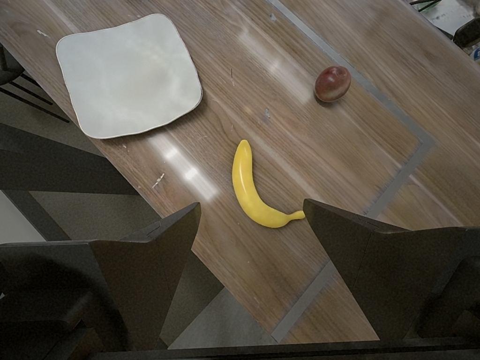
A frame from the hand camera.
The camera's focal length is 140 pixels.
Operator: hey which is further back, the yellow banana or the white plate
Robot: Comparing the white plate and the yellow banana, the more distant object is the white plate.
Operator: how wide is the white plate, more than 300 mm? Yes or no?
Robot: no
